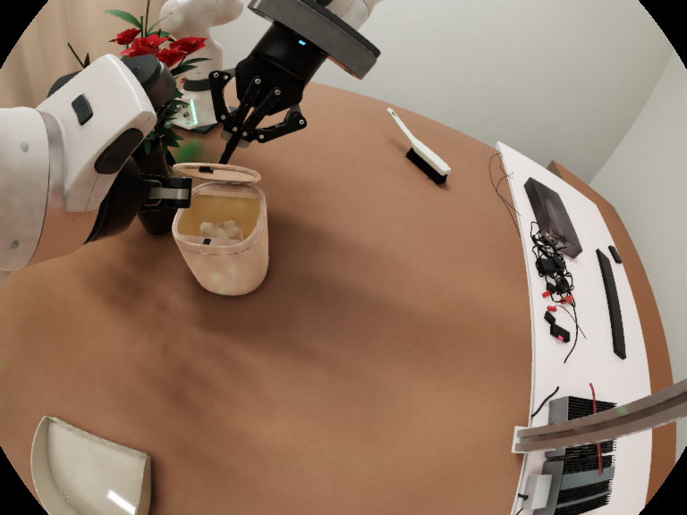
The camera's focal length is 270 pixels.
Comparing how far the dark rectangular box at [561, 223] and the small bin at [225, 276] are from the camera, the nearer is the small bin.
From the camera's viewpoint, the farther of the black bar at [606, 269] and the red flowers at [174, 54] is the black bar.
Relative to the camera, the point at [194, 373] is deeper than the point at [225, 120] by 0.081 m.
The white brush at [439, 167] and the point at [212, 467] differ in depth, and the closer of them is the point at [212, 467].
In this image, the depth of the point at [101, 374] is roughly 0.272 m.
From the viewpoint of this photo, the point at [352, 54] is 0.181 m away.
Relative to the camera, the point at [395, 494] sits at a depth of 0.268 m.
